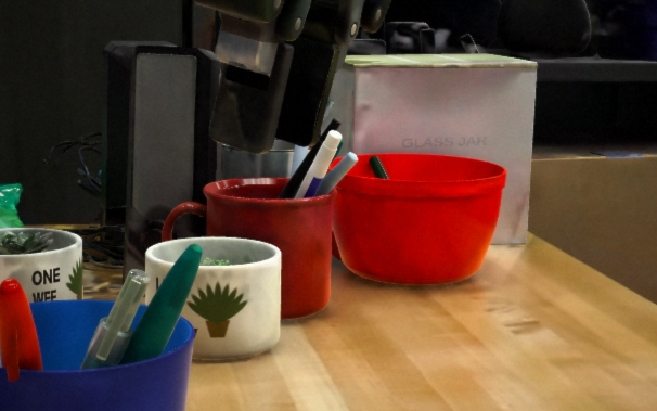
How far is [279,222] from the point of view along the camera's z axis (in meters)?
0.71

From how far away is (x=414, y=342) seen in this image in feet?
2.25

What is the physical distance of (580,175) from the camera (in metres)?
1.50

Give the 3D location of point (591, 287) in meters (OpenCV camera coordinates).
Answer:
(0.193, 0.060, 0.828)

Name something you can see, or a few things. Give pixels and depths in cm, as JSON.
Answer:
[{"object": "green pen", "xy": [168, 296], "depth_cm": 34.3}]

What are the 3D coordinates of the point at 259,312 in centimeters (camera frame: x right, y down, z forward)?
(-4.0, 6.2, 64.7)

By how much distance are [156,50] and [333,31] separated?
1.258 ft

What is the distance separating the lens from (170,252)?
27.25 inches

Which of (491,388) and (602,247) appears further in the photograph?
(602,247)

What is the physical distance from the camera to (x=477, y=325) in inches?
28.54

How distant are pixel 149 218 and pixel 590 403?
0.34 m

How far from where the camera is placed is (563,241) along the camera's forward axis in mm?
1506

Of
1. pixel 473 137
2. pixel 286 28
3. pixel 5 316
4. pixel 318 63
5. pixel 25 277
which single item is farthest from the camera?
pixel 473 137

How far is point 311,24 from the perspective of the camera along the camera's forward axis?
0.40 meters

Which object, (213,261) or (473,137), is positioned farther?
(473,137)

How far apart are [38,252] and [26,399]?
1.152ft

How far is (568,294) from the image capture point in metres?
0.81

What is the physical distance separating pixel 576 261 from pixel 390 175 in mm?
165
